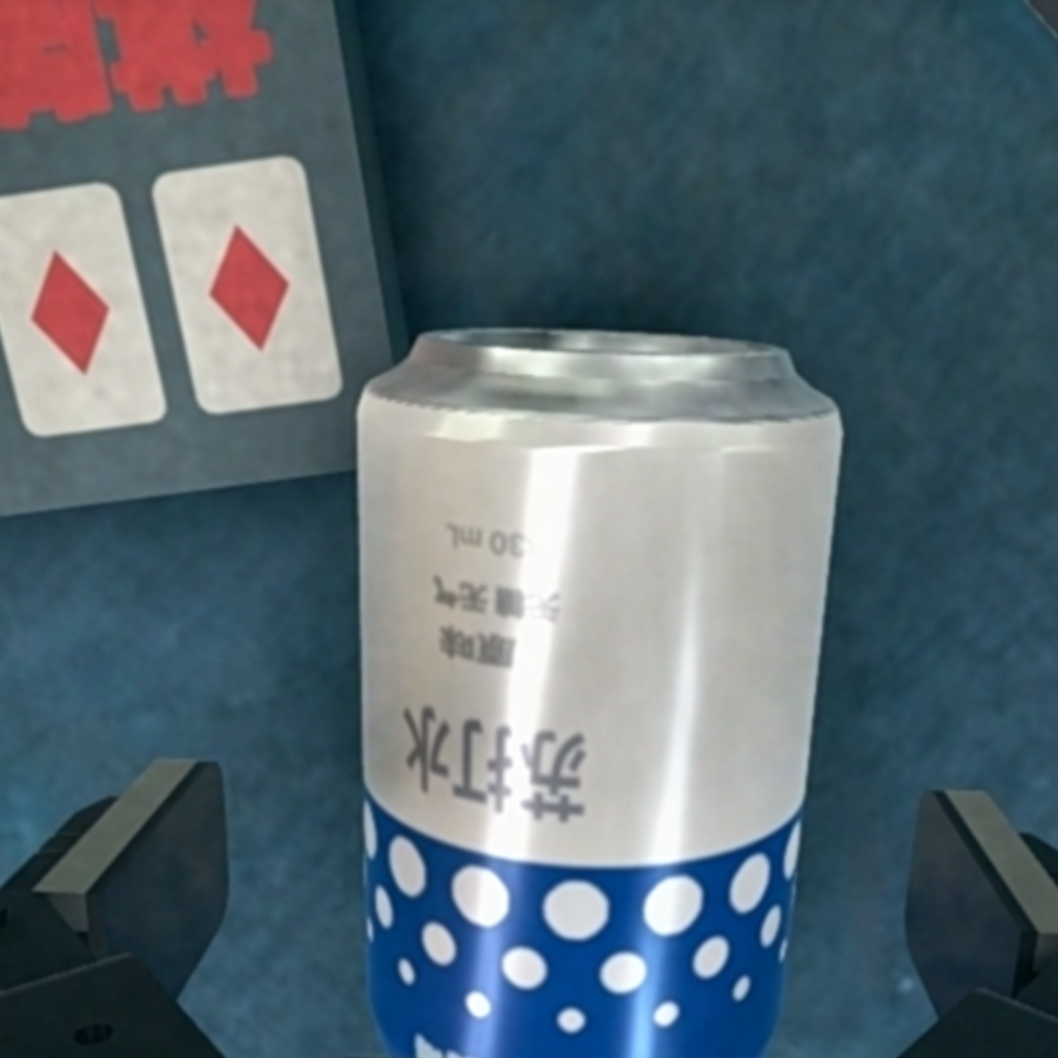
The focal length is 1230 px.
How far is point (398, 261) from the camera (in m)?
0.193
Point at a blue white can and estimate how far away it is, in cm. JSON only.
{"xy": [575, 764], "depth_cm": 14.8}
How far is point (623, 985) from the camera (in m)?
0.158
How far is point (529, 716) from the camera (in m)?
0.147
